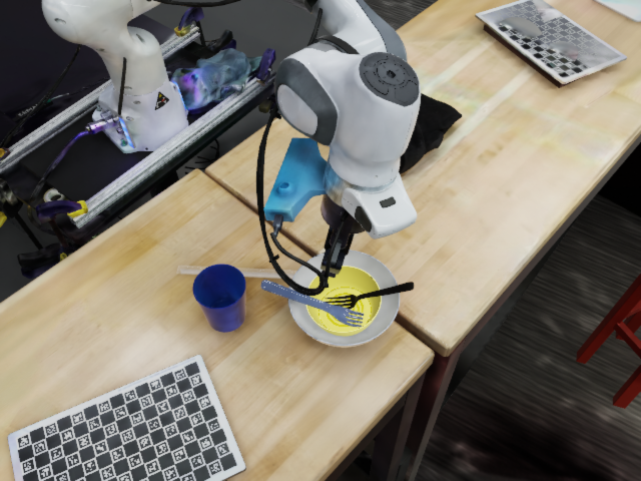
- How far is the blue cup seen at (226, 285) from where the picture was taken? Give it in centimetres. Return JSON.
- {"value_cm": 101.8}
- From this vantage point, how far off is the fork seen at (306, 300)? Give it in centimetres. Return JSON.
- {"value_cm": 96.7}
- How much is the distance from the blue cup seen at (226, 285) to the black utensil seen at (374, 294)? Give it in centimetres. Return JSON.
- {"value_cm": 24.5}
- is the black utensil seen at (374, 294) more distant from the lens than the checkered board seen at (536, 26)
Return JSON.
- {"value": false}
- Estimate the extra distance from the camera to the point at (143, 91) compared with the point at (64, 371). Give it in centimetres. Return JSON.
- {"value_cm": 23.7}
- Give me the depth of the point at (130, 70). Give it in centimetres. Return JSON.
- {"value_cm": 116.8}
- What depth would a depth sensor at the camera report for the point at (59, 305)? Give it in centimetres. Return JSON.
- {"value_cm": 105.1}
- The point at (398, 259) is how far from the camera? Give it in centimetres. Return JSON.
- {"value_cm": 109.8}
